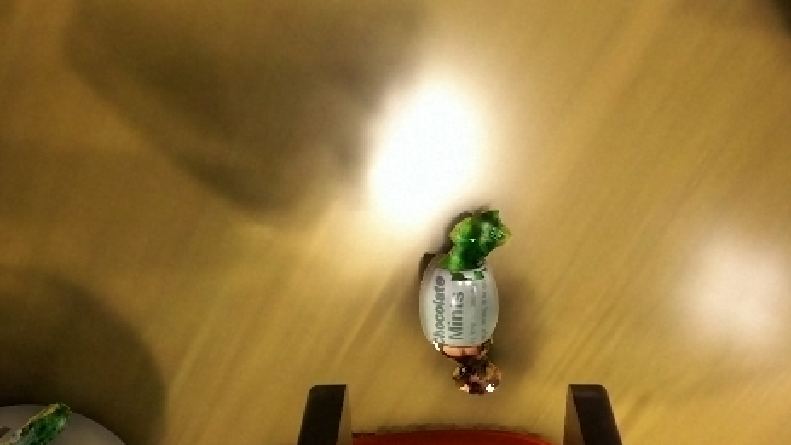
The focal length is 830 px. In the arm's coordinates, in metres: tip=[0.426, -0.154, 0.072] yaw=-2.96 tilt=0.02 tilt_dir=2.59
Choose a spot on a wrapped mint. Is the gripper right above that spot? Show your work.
Wrapped mint: at (461, 331)
Where the gripper would land: (447, 277)
Gap right in the image ≈ 0.004 m
Gap up in the image ≈ -0.015 m
Image right, in the arm's axes = (cos(yaw), sin(yaw)) = (cos(-2.96), sin(-2.96)) = (-0.984, -0.181)
Image up, in the arm's axes = (-sin(yaw), cos(yaw)) = (0.181, -0.984)
Move = gap right * image right + gap up * image up = 0.004 * (-0.984, -0.181) + (-0.015) * (0.181, -0.984) = (-0.007, 0.014) m
Target = tip + move = (0.426, -0.154) + (-0.007, 0.014) = (0.419, -0.140) m
Length of the move = sqrt((-0.007)^2 + 0.014^2) = 0.016 m
Lined up (within 0.02 m)? 0.016 < 0.02, so yes
